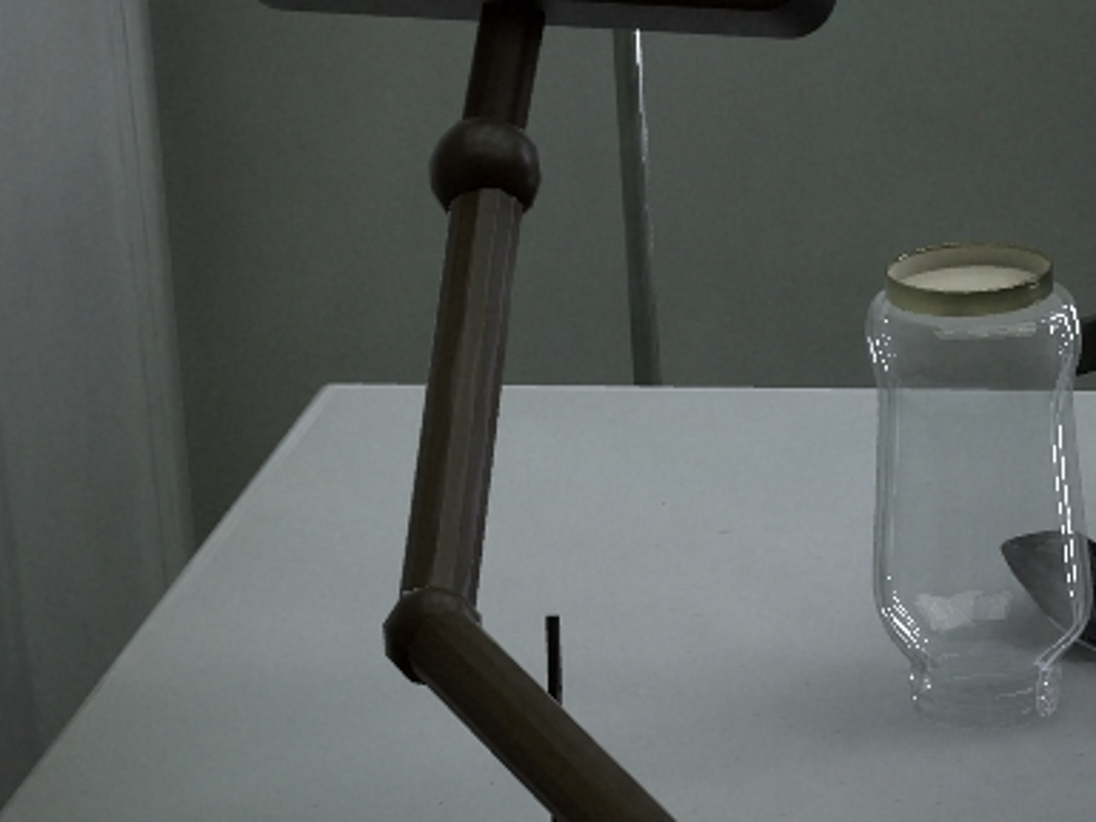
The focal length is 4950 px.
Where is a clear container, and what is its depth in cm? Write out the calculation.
Position in the image: (960, 458)
Edges: (876, 511), (1084, 504)
Span in pixels = √((1084 − 876)² + (511 − 504)²) = 208 px
Actual span ≈ 8.1 cm
Depth = focal length × actual span ÷ span in pixels = 4950 × 8.1 ÷ 208 = 192.8 cm
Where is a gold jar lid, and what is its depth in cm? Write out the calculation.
Position in the image: (997, 264)
Edges: (885, 279), (1052, 279)
Span in pixels = 1052 − 885 = 167 px
Actual span ≈ 6.4 cm
Depth = focal length × actual span ÷ span in pixels = 4950 × 6.4 ÷ 167 = 189.7 cm
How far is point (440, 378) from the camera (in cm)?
128.5
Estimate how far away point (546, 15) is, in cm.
136.0
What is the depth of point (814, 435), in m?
2.299
